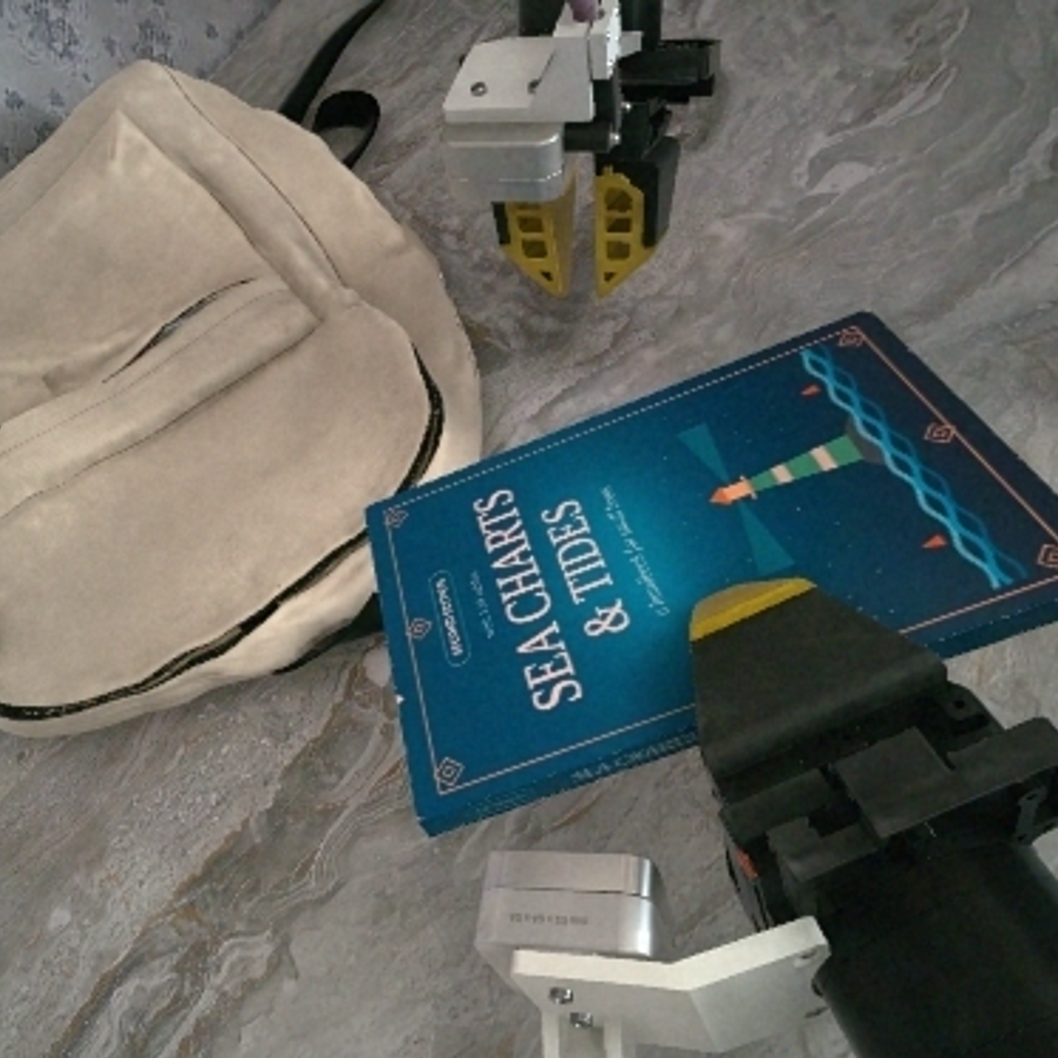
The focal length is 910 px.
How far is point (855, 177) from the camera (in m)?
0.495
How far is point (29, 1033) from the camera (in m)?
0.378
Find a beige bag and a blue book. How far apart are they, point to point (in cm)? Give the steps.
Beige bag: at (129, 540), depth ≈ 45.1 cm
Blue book: at (486, 622), depth ≈ 30.1 cm
Gap across the image ≈ 17.2 cm
Depth gap = 45.1 - 30.1 = 15.0 cm
Total distance = sqrt(gap across the image^2 + depth gap^2) = sqrt(17.2^2 + 15.0^2) = 22.8 cm
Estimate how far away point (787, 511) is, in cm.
28.9
